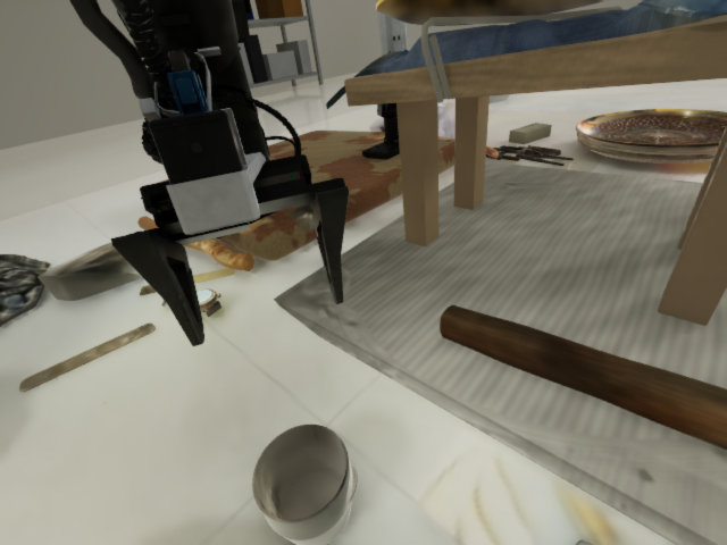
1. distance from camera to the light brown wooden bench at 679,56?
23.9 cm
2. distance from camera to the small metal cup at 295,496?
26.9 cm
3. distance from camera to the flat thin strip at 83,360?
43.3 cm
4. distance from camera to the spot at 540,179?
72.7 cm
